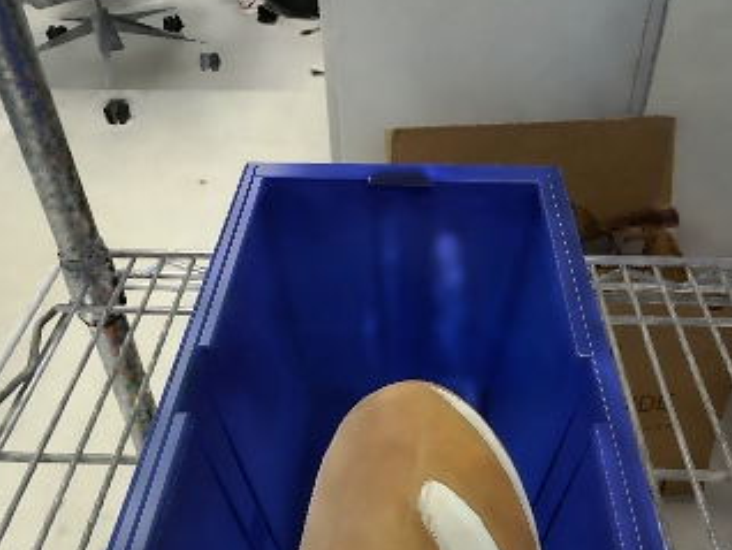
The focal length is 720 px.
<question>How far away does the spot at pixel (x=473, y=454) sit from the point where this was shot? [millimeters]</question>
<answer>175 millimeters.</answer>
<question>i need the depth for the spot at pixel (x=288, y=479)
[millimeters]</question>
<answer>332 millimeters.</answer>
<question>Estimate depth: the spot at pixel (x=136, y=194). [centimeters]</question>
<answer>180.0 centimeters.</answer>
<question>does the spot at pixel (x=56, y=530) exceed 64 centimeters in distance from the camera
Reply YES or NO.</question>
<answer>YES.</answer>
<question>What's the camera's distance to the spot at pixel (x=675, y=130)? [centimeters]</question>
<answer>107.9 centimeters.</answer>
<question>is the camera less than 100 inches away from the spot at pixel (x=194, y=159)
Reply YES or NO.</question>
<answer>YES.</answer>
